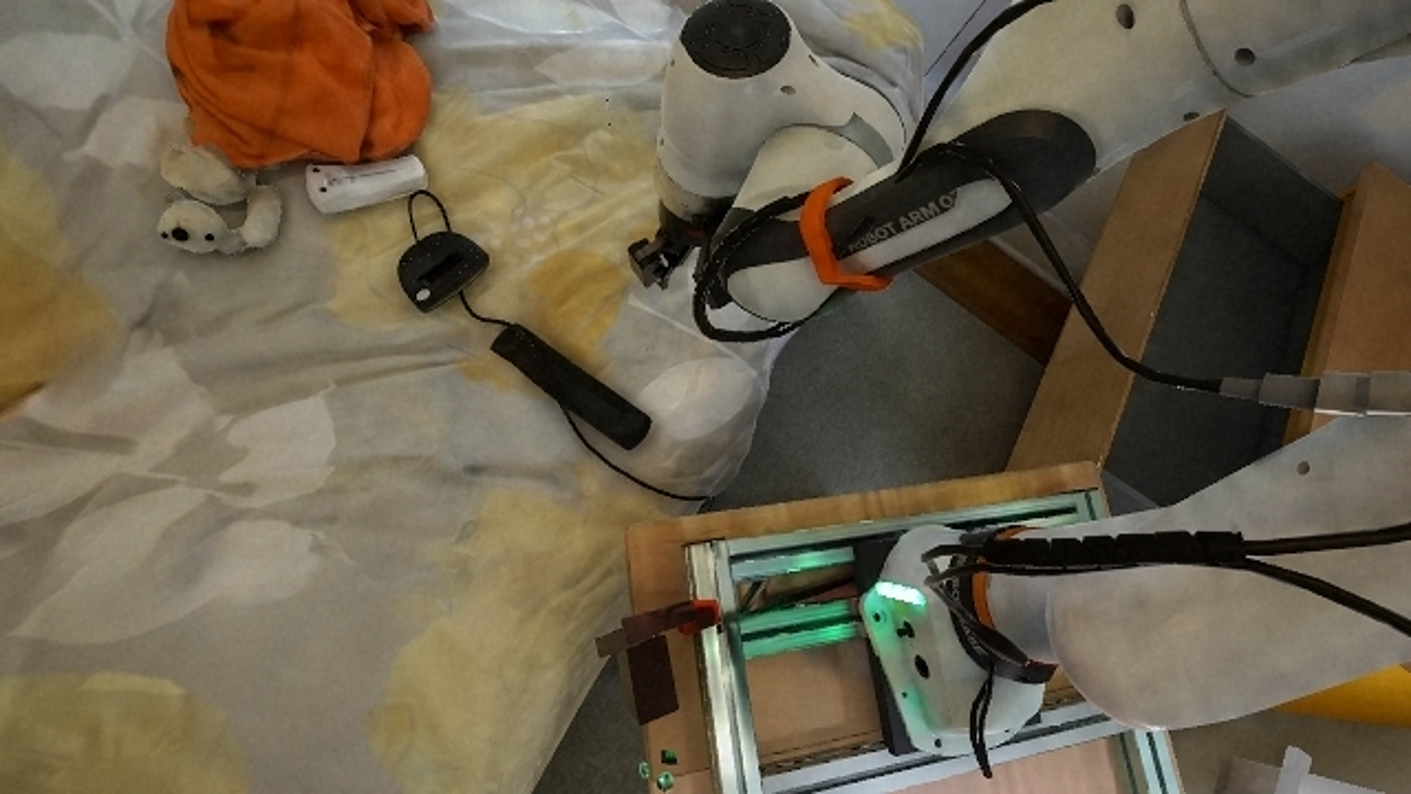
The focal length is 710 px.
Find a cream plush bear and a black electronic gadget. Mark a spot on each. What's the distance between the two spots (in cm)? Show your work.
Cream plush bear: pixel (208, 230), depth ≈ 76.4 cm
Black electronic gadget: pixel (442, 256), depth ≈ 82.6 cm
Offset across the image ≈ 23.0 cm
Depth offset = 82.6 − 76.4 = 6.2 cm
Distance = √(offset across the image² + depth offset²) = √(23.0² + 6.2²) = 23.8 cm
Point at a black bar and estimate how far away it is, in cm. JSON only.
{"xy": [589, 393], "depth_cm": 84.2}
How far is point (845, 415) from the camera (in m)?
1.71
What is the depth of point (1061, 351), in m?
1.25
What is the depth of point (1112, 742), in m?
0.81
